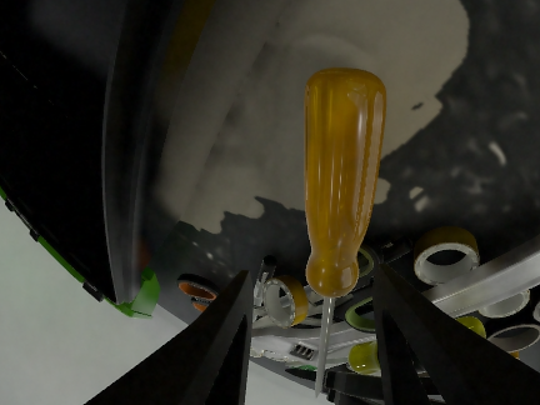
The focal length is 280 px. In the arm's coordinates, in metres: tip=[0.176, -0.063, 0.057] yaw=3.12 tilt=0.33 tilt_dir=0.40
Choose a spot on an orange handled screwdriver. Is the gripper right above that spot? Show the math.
Orange handled screwdriver: pixel (336, 146)
Where the gripper would land: (327, 237)
Gap right in the picture ≈ 0.000 m
Gap up in the picture ≈ 0.038 m
Picture right, in the arm's axes = (cos(yaw), sin(yaw)) = (cos(3.12), sin(3.12)) = (-1.000, 0.022)
Picture up, in the arm's axes = (-sin(yaw), cos(yaw)) = (-0.022, -1.000)
Move = gap right × picture right + gap up × picture up = 0.000 × (-1.000, 0.022) + 0.038 × (-0.022, -1.000) = (-0.001, -0.038) m
Target = tip + move = (0.176, -0.063) + (-0.001, -0.038) = (0.175, -0.101) m
Distance to move = √((-0.001)² + (-0.038)²) = 0.038 m
Lined up (within 0.02 m)? 0.038 ≥ 0.02, so no
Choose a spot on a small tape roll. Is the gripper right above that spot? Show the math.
Small tape roll: pixel (426, 274)
Where the gripper would land: (327, 237)
Gap right in the picture ≈ 0.053 m
Gap up in the picture ≈ -0.035 m
Picture right, in the arm's axes = (cos(yaw), sin(yaw)) = (cos(3.12), sin(3.12)) = (-1.000, 0.022)
Picture up, in the arm's axes = (-sin(yaw), cos(yaw)) = (-0.022, -1.000)
Move = gap right × picture right + gap up × picture up = 0.053 × (-1.000, 0.022) + (-0.035) × (-0.022, -1.000) = (-0.052, 0.036) m
Target = tip + move = (0.176, -0.063) + (-0.052, 0.036) = (0.124, -0.027) m
Distance to move = √((-0.052)² + 0.036²) = 0.063 m
Lined up (within 0.02 m)? 0.063 ≥ 0.02, so no
